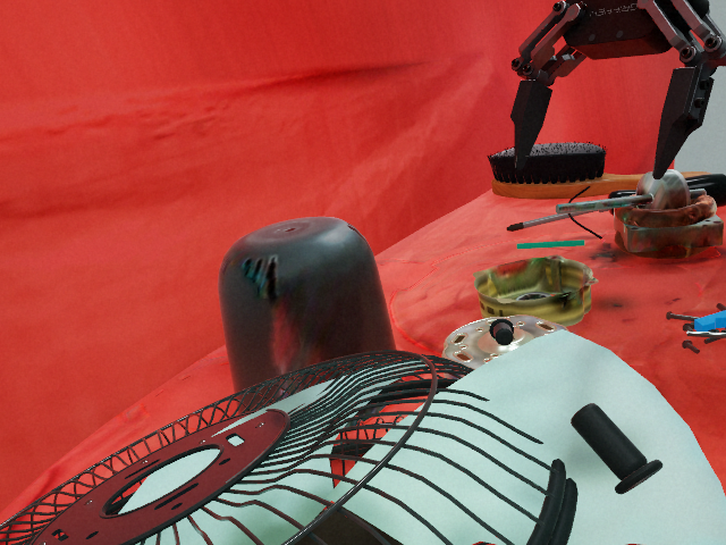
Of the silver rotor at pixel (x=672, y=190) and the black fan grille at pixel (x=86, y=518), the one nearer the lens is the black fan grille.
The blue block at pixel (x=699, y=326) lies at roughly 43.1 cm from the camera.
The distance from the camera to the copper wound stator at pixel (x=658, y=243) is 54.1 cm.
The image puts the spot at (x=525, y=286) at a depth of 54.0 cm.
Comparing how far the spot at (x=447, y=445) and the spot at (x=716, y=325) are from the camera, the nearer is the spot at (x=447, y=445).
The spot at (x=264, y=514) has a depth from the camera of 21.3 cm.
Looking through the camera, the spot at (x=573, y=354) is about 22.3 cm away.
